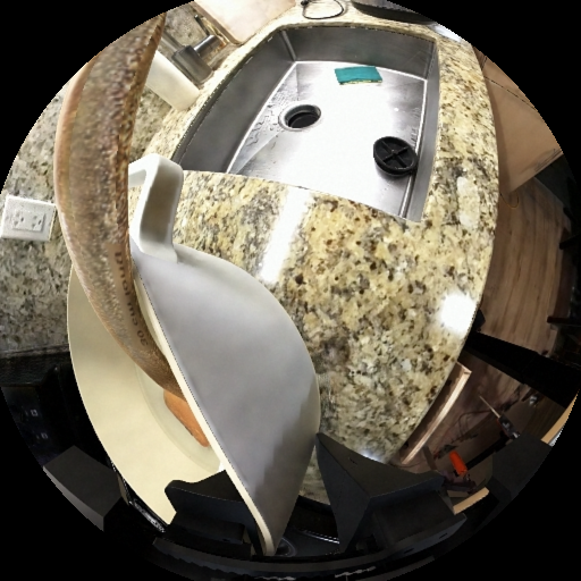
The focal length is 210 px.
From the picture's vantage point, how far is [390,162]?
304mm

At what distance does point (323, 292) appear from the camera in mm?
201

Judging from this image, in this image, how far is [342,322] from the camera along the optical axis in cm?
19.6

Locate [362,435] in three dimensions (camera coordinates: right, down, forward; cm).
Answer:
(8.0, 16.1, 18.6)

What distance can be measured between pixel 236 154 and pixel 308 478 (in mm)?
619

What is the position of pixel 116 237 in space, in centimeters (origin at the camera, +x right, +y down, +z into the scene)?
(-3.6, -1.1, 3.2)

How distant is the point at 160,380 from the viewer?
3.30 inches

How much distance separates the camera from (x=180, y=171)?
6.7 centimetres

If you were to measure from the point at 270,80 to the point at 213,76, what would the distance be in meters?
0.169

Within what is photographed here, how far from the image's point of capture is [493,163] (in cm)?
13.6

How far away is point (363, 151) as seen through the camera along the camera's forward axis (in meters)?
0.328

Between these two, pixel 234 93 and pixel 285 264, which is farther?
pixel 234 93

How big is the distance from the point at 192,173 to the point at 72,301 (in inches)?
9.27

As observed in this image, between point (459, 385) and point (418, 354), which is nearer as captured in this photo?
point (418, 354)

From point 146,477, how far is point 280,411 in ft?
0.708

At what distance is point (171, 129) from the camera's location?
0.924 ft

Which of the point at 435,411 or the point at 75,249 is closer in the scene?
the point at 75,249
